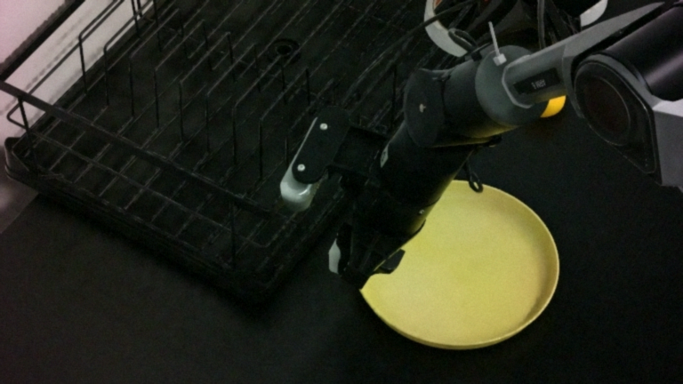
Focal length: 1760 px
Camera-to-spot at pixel (180, 0) range? [feet] No need to be exact. Return JSON. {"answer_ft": 6}
please estimate depth for the spot at pixel (261, 171)
[feet] No need to be exact. Return JSON. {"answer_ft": 5}
Camera-to-spot at pixel (478, 281) range? [feet] No need to be exact. Return JSON. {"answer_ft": 5}
